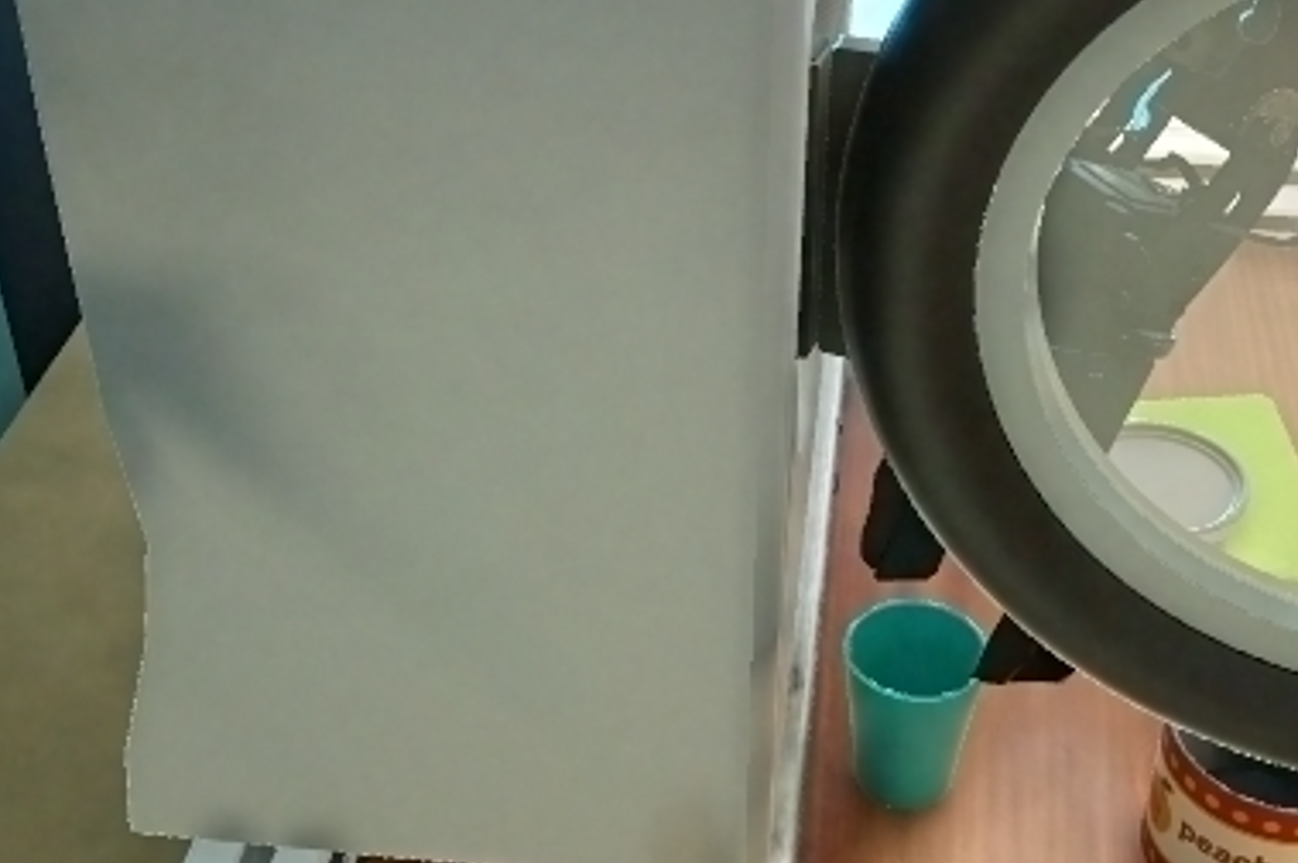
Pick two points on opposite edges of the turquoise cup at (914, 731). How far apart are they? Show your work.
Real size ≈ 6.2 cm
Edge pixels: (914, 600), (914, 807)
Size in the image = 807 − 600 = 207 px
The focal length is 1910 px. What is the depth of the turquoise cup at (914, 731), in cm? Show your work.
Depth = focal length × real size ÷ size in the image = 1910 × 6.2 ÷ 207 = 57.2 cm
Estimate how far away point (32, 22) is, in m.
0.367
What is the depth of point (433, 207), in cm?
38.1
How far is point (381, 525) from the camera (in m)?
0.433
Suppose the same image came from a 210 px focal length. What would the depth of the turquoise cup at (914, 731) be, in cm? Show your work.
Depth = focal length × real size ÷ size in the image = 210 × 6.2 ÷ 207 = 6.3 cm
